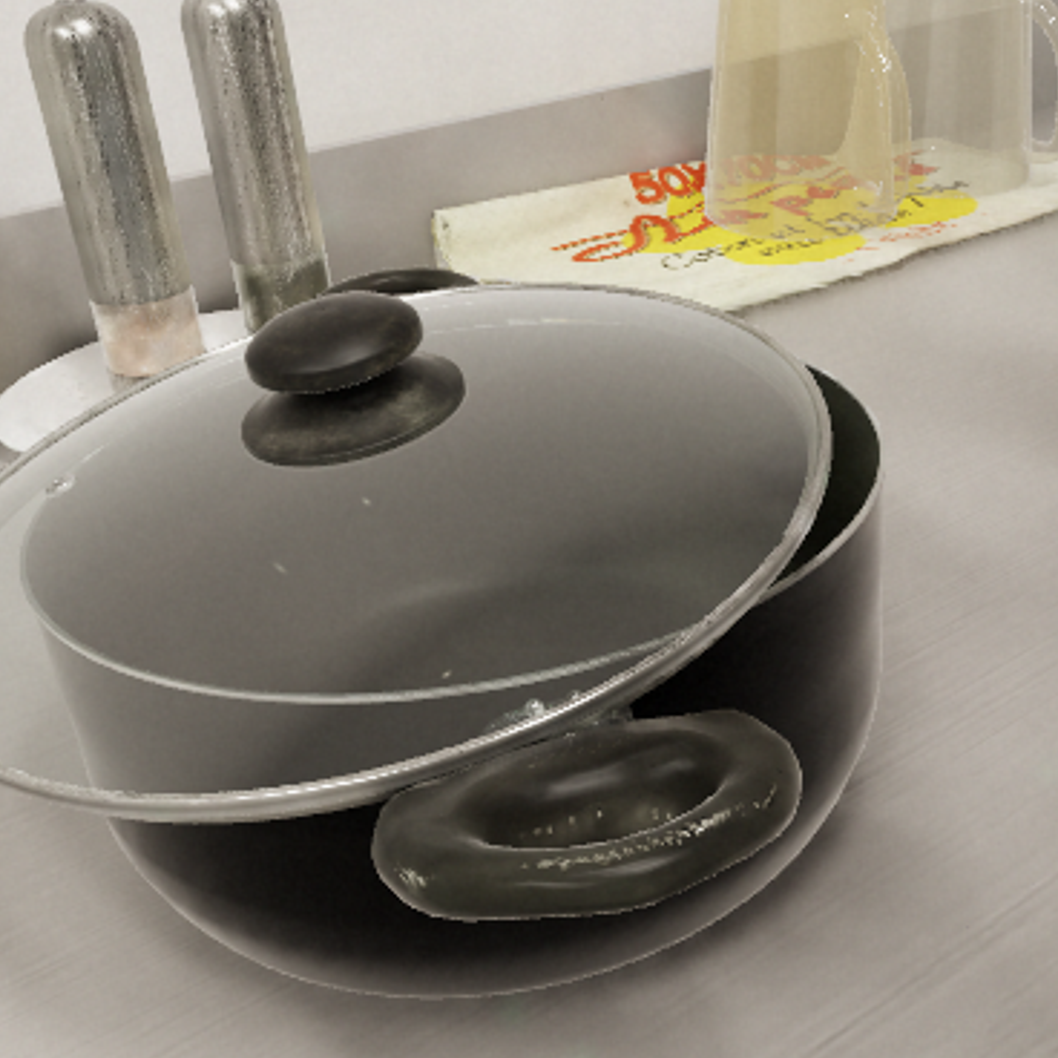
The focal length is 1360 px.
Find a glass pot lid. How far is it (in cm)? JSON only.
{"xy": [320, 521], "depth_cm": 31.2}
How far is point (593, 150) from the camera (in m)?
0.997
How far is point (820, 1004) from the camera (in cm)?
33.1
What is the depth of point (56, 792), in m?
0.270
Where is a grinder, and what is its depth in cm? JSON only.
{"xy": [242, 130], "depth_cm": 69.2}
